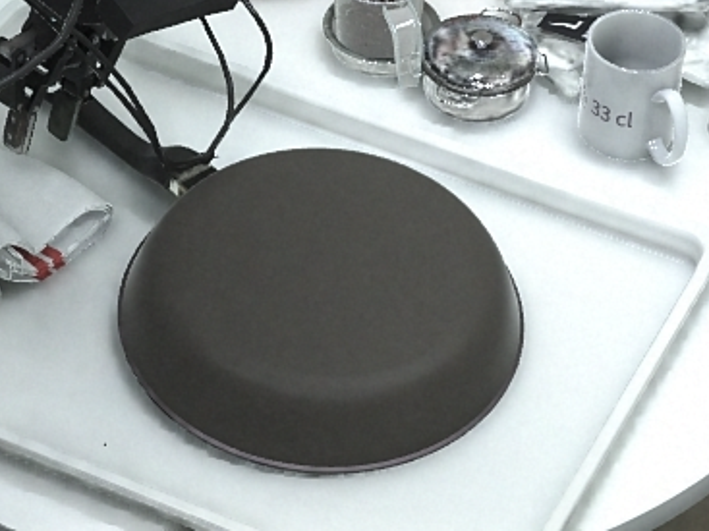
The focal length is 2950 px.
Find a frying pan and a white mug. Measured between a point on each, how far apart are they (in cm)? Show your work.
Frying pan: at (327, 263), depth ≈ 222.3 cm
White mug: at (636, 43), depth ≈ 246.9 cm
Difference across the image ≈ 28.6 cm
Depth difference = 246.9 - 222.3 = 24.6 cm
Total distance = √(difference across the image² + depth difference²) = √(28.6² + 24.6²) = 37.7 cm
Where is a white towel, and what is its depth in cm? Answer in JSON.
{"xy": [6, 228], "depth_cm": 225.4}
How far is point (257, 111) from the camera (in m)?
2.452
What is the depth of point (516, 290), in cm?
230.2
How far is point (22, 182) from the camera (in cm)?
230.9
